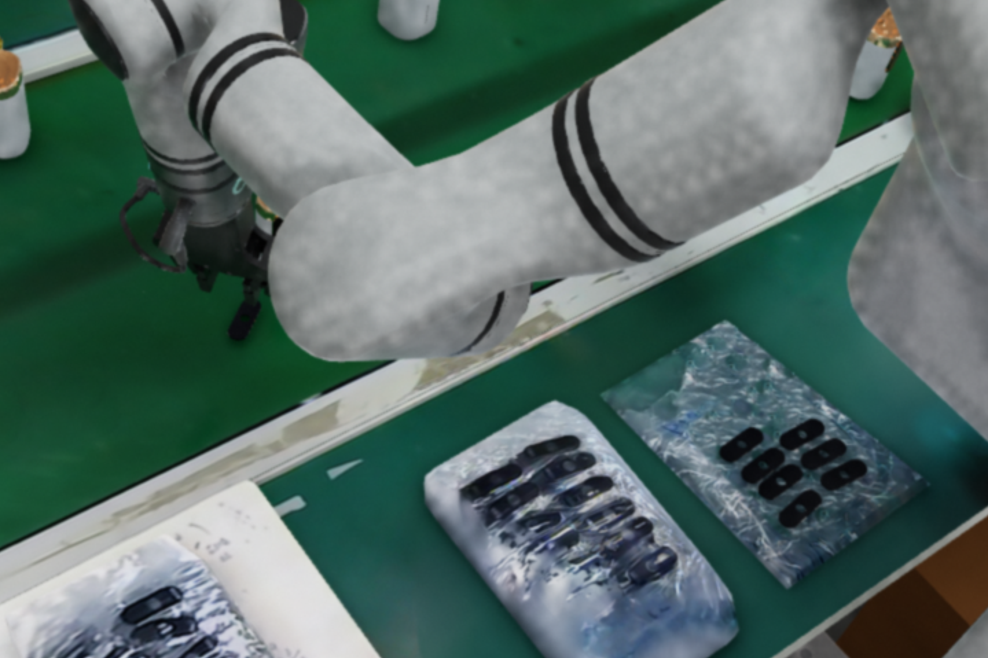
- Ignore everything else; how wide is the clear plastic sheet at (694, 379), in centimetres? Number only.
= 20.0
